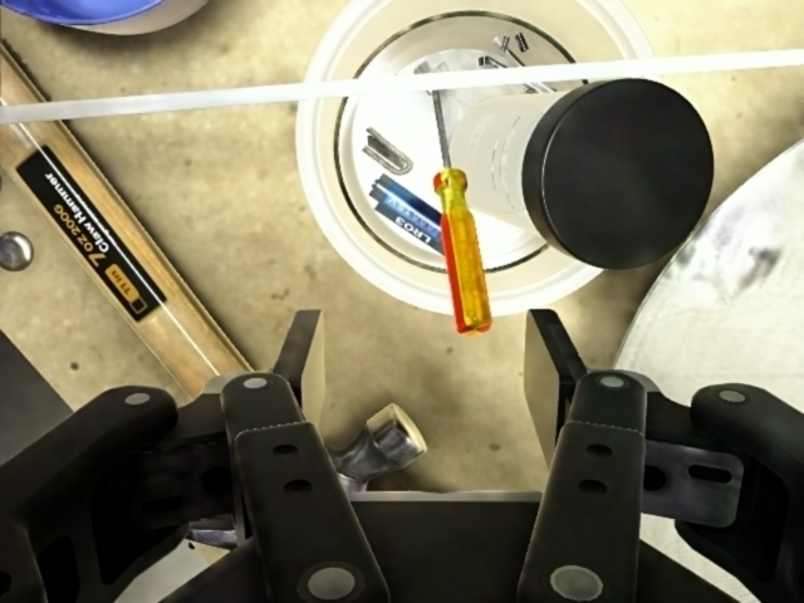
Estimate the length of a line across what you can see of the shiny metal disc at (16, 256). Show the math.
Physical size ≈ 1.5 cm
Edge pixels: (16, 232), (16, 271)
Size in pixels = 271 - 232 = 39 px
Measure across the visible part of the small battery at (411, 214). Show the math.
Physical size ≈ 1.4 cm
Edge pixels: (402, 228), (422, 199)
Size in pixels = sqrt((422 - 402)^2 + (228 - 199)^2) = 35 px
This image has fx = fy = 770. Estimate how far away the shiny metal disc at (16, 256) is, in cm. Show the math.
Depth = focal length * physical size / size in pixels = 770 * 1.5 / 39 = 29.6 cm
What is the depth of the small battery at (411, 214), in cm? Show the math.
Depth = focal length * physical size / size in pixels = 770 * 1.4 / 35 = 30.8 cm
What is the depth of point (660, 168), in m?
0.203
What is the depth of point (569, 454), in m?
0.103
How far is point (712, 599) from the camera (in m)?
0.087
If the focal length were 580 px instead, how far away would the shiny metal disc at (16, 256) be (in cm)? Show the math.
Depth = focal length * physical size / size in pixels = 580 * 1.5 / 39 = 22.3 cm
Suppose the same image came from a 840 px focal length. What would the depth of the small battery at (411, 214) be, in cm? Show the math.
Depth = focal length * physical size / size in pixels = 840 * 1.4 / 35 = 33.6 cm
